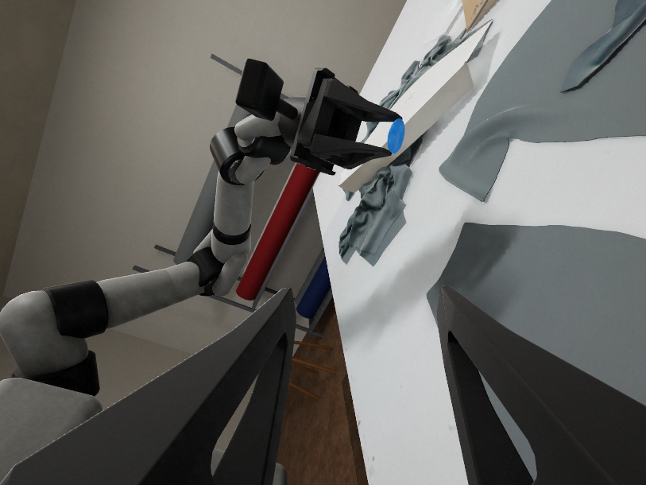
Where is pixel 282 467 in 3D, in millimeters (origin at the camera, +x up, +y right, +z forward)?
(-349, -61, 534)

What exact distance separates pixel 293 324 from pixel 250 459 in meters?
0.040

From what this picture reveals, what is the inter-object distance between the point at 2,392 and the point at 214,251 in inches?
12.65

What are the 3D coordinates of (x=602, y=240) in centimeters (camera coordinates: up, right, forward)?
(0.2, 20.2, 23.1)

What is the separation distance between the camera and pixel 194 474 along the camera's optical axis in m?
0.054

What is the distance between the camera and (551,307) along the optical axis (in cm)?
24.8

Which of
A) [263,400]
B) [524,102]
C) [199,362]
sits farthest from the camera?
[524,102]

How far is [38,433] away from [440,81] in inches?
28.52

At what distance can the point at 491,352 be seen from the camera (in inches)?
2.67

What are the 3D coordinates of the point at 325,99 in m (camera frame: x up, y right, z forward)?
(0.147, 0.004, 0.352)

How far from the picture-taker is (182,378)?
0.209 feet

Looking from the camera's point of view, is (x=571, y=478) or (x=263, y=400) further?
(x=263, y=400)

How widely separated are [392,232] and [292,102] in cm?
28.6

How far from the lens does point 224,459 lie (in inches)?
3.50

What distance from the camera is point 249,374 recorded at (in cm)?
7.5

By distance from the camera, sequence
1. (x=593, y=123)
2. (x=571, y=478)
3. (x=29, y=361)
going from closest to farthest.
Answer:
1. (x=571, y=478)
2. (x=593, y=123)
3. (x=29, y=361)

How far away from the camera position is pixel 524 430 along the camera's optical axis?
0.056 metres

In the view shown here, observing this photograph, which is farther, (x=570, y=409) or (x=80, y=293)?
(x=80, y=293)

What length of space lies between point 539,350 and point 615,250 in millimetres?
223

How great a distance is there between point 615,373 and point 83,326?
24.62 inches

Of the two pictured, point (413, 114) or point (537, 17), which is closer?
point (537, 17)

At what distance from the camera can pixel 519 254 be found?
0.979 ft

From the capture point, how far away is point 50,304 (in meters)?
0.507
